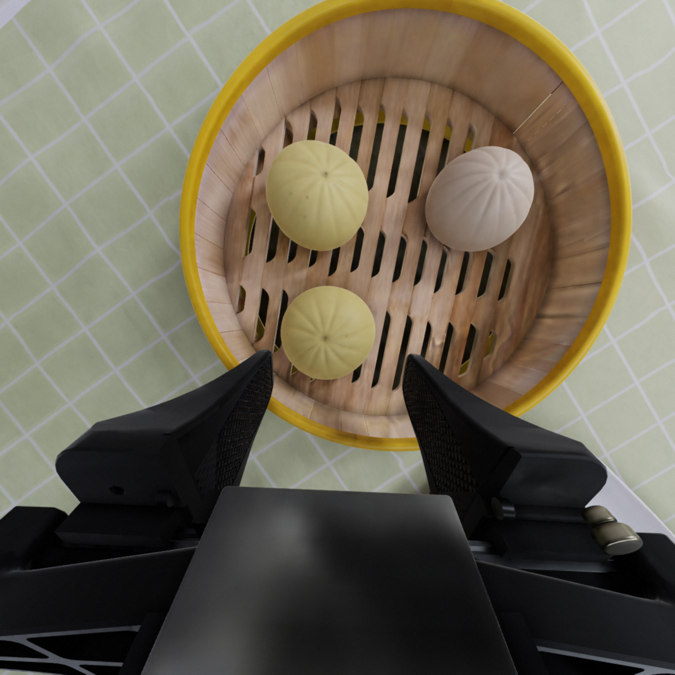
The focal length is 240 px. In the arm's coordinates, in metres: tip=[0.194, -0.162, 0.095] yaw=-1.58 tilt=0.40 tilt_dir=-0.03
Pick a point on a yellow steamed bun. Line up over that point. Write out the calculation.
Yellow steamed bun: at (309, 326)
Going straight down, the gripper lands at: (339, 364)
Offset right in the image: about -0.016 m
Offset up in the image: about 0.020 m
Image right, in the arm's axes = (cos(yaw), sin(yaw)) = (cos(-1.58), sin(-1.58)) = (-0.009, -1.000)
Image up, in the arm's axes = (-sin(yaw), cos(yaw)) = (1.000, -0.009)
Move = offset right * image right + offset up * image up = -0.016 * (-0.009, -1.000) + 0.020 * (1.000, -0.009) = (0.020, 0.016) m
Goal = tip + move = (0.194, -0.162) + (0.020, 0.016) = (0.214, -0.146) m
Length of the move = sqrt(0.020^2 + 0.016^2) = 0.026 m
Lined up before moving (within 0.02 m)? 0.026 >= 0.02, so no
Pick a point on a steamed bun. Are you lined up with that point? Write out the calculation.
Steamed bun: at (473, 209)
Going straight down, the gripper lands at: (339, 364)
Offset right in the image: about 0.064 m
Offset up in the image: about 0.082 m
Image right, in the arm's axes = (cos(yaw), sin(yaw)) = (cos(-1.58), sin(-1.58)) = (-0.009, -1.000)
Image up, in the arm's axes = (-sin(yaw), cos(yaw)) = (1.000, -0.009)
Move = offset right * image right + offset up * image up = 0.064 * (-0.009, -1.000) + 0.082 * (1.000, -0.009) = (0.081, -0.065) m
Goal = tip + move = (0.194, -0.162) + (0.081, -0.065) = (0.275, -0.227) m
Length of the move = sqrt(0.081^2 + (-0.065)^2) = 0.104 m
Lined up (within 0.02 m)? 0.104 >= 0.02, so no
